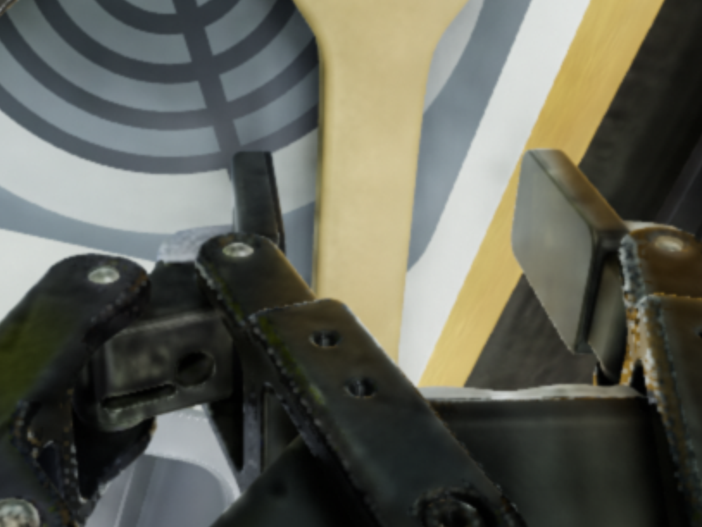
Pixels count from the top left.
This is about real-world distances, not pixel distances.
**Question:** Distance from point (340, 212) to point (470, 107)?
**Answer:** 3.3 cm

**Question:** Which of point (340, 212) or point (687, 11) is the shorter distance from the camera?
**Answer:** Point (340, 212)

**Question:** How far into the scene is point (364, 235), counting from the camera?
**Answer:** 17.8 cm

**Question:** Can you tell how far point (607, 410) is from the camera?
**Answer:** 10.2 cm

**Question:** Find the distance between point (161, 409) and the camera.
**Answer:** 12.5 cm

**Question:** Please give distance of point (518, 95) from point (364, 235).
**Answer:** 4.0 cm

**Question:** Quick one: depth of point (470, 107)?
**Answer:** 17.9 cm

